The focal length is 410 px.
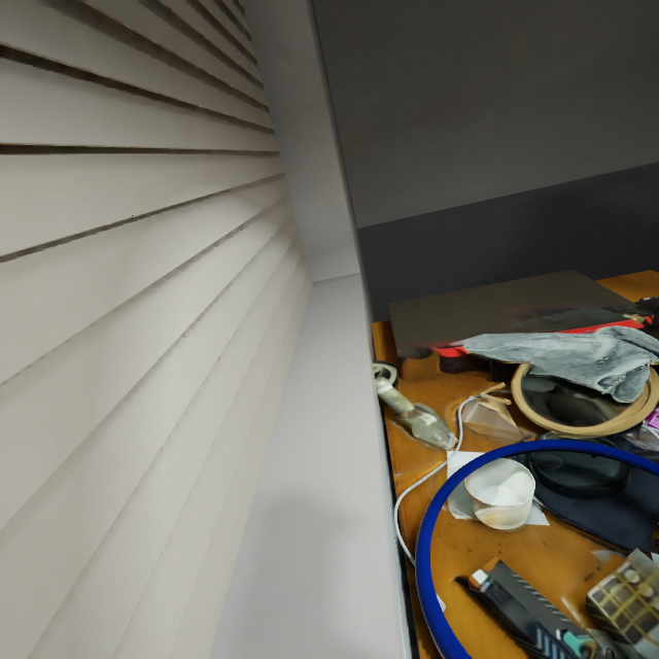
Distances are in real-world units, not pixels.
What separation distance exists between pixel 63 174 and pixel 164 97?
207 mm

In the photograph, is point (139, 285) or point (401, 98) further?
point (401, 98)

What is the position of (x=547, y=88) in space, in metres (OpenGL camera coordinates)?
(0.885, 0.981, -1.661)

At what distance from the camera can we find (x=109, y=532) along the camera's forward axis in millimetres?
200

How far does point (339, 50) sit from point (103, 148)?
171.9cm

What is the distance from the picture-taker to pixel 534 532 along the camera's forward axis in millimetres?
391

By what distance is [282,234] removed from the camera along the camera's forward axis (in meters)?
0.751

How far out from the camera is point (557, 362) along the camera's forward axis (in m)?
0.537

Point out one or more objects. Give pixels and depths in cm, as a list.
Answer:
- small white tub [491,485]: 44.6 cm
- grey cloth [607,360]: 50.2 cm
- translucent bag [472,417]: 56.1 cm
- blue ring [436,628]: 31.2 cm

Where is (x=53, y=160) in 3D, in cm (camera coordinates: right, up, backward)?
(-14.2, 8.7, -21.1)

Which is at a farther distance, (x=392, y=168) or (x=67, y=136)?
(x=392, y=168)

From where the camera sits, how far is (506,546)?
385 mm

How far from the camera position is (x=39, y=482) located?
6.23 inches

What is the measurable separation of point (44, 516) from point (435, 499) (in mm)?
338

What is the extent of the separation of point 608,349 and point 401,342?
1.009ft

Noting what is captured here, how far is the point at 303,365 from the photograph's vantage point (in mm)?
591

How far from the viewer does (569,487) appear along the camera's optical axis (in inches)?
15.96

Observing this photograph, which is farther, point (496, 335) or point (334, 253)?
point (334, 253)
